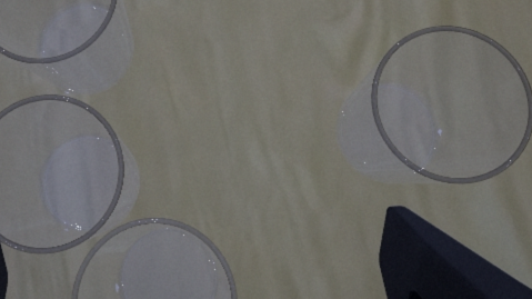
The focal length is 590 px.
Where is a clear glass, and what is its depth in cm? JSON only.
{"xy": [477, 121], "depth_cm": 23.3}
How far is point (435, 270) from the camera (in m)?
0.087
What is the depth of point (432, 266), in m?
0.088
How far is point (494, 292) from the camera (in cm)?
7.4
